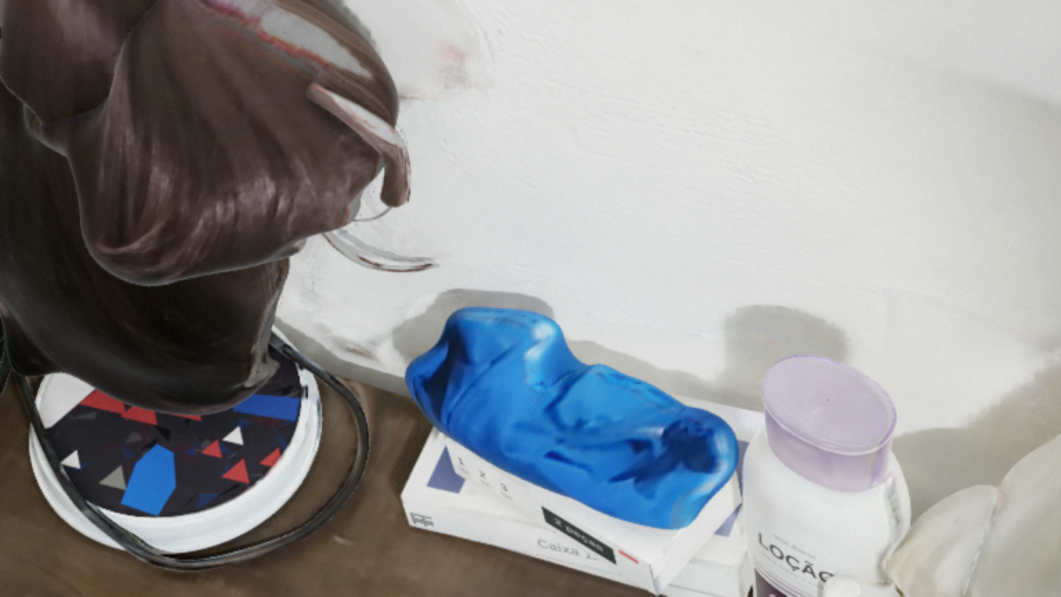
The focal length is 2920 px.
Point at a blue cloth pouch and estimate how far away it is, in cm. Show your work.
Pixel: (652, 474)
Endpoints: (437, 342), (708, 500)
Size in pixels = √((708 − 437)² + (500 − 342)²) = 314 px
True size ≈ 15.8 cm
Depth = focal length × true size / size in pixels = 2920 × 15.8 / 314 = 146.9 cm
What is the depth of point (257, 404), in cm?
149.3
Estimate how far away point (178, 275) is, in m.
1.257
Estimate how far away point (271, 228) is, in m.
1.246
